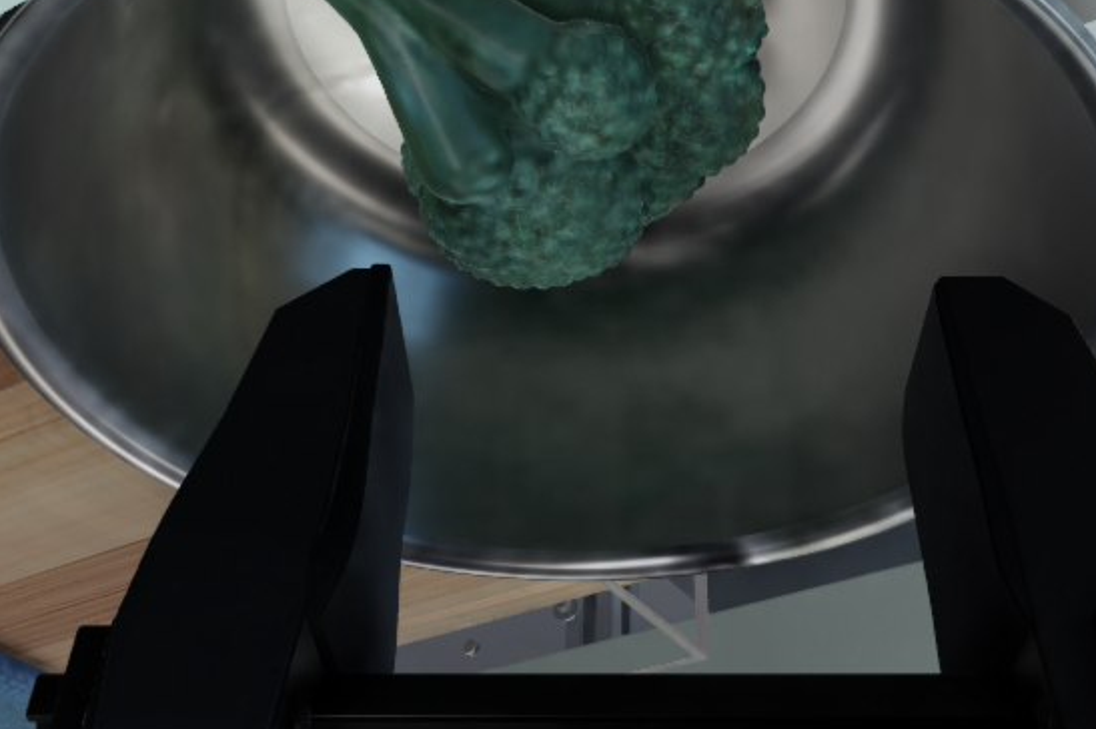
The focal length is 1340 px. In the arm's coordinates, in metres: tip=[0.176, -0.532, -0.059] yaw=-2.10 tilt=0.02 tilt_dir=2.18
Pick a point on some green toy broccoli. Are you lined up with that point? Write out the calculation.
Green toy broccoli: at (545, 135)
Going straight down, the gripper lands at: (655, 143)
Gap right in the picture ≈ -0.012 m
Gap up in the picture ≈ 0.008 m
Picture right, in the arm's axes = (cos(yaw), sin(yaw)) = (cos(-2.10), sin(-2.10)) = (-0.505, -0.863)
Picture up, in the arm's axes = (-sin(yaw), cos(yaw)) = (0.863, -0.505)
Move = gap right * picture right + gap up * picture up = -0.012 * (-0.505, -0.863) + 0.008 * (0.863, -0.505) = (0.013, 0.006) m
New position = tip + move = (0.176, -0.532) + (0.013, 0.006) = (0.189, -0.526) m
Length of the move = sqrt(0.013^2 + 0.006^2) = 0.014 m
Lined up (within 0.02 m)? 0.014 < 0.02, so yes
